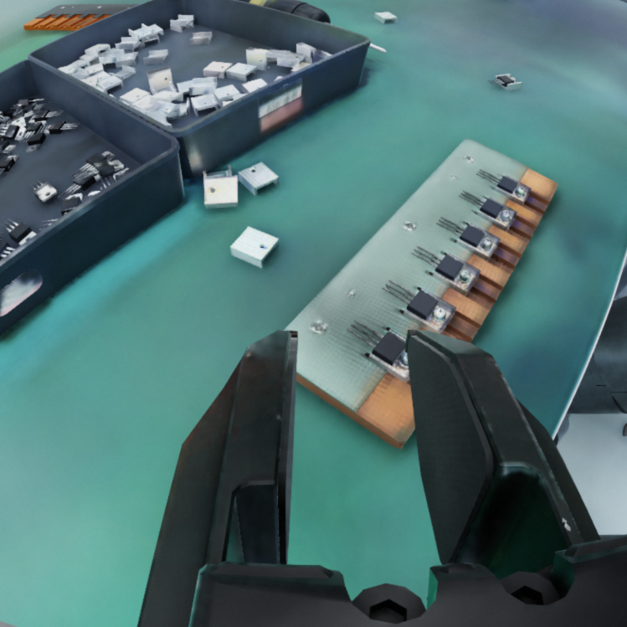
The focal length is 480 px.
Which sits closer to the camera, pixel [398, 193] or pixel [418, 79], in this frame?
[a] pixel [418, 79]
[b] pixel [398, 193]
b
What's the 3D distance pixel [57, 84] to pixel [418, 79]?
[a] 40 centimetres
[b] 26 centimetres
b
Pixel [57, 84] closer than 70 centimetres to the lens?
[a] No
[b] Yes
b
Say the depth of pixel [166, 113].
[a] 42 centimetres
[b] 27 centimetres
[c] 66 centimetres
[d] 17 centimetres
b
What depth does the camera see pixel [553, 153] at?
[a] 27 centimetres
[b] 90 centimetres
[c] 50 centimetres
[d] 15 centimetres
a
